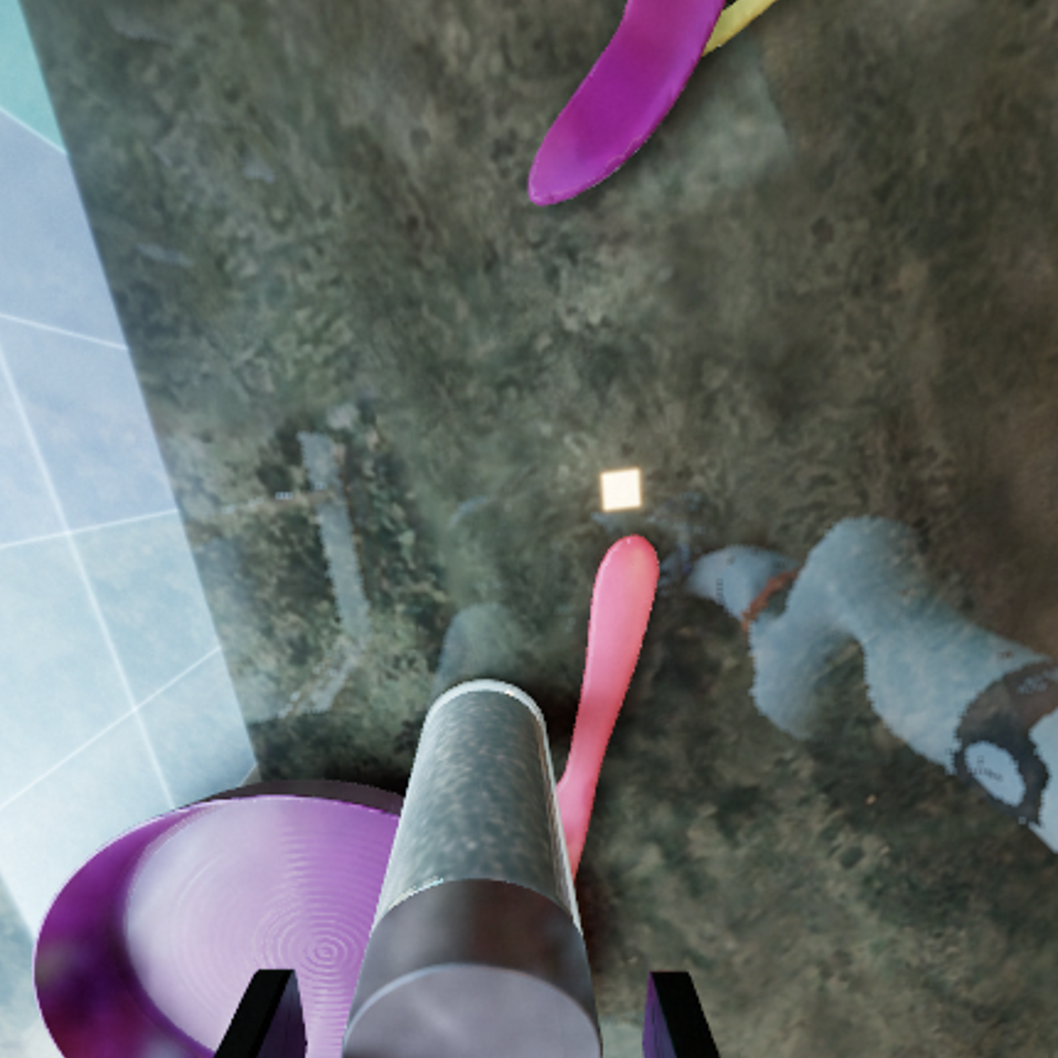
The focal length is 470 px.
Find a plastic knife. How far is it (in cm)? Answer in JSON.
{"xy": [576, 791], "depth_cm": 16.6}
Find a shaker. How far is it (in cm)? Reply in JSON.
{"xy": [488, 786], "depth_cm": 10.8}
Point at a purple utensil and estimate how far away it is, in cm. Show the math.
Position in the image: (606, 141)
Edges: (590, 71), (666, 114)
Apparent span = √((666 − 590)² + (114 − 71)²) = 87 px
Real span ≈ 2.0 cm
Distance = focal length × real span / apparent span = 470 × 2.0 / 87 = 10.8 cm
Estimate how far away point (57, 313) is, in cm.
12.7
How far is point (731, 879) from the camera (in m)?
0.186
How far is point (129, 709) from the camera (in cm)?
16.0
